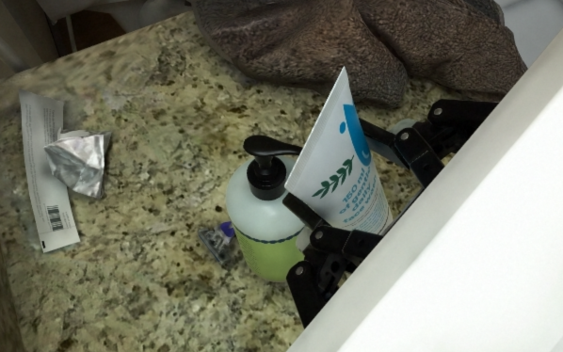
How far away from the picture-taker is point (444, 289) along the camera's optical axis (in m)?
0.11

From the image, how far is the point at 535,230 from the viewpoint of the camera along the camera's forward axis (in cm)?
11.5

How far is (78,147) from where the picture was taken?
0.55 meters

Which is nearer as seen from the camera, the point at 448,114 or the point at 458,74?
the point at 448,114

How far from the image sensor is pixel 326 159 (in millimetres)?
252

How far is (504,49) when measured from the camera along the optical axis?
0.51 metres

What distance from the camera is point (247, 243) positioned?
0.43 meters

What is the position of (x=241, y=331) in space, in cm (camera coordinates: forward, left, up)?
(48.4, 3.4, -13.2)

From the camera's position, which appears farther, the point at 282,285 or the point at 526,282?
the point at 282,285

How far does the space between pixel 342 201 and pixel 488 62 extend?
0.31 meters

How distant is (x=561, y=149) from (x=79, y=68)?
0.60m

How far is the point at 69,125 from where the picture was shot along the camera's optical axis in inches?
23.51

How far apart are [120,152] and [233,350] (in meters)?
0.23

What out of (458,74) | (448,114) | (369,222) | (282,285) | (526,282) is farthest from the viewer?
(458,74)

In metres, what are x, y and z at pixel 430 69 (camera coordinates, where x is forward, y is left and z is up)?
(0.554, -0.147, 0.105)

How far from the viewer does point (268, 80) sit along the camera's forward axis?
0.59m

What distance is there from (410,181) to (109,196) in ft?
0.94
